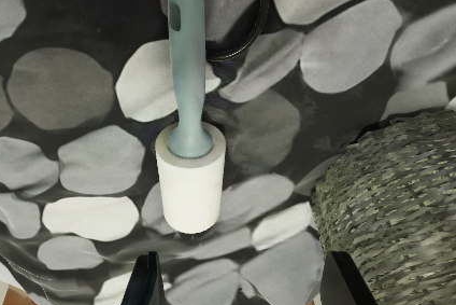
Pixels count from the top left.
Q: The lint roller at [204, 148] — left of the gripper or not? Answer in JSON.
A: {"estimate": true}
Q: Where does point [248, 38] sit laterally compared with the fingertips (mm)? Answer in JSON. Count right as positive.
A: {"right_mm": 16}
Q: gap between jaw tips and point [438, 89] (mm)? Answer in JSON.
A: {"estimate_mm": 293}
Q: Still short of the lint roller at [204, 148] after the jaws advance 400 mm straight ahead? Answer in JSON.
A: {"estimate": false}
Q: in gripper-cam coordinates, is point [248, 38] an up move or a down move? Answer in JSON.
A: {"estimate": "up"}
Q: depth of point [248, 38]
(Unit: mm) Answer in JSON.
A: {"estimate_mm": 239}
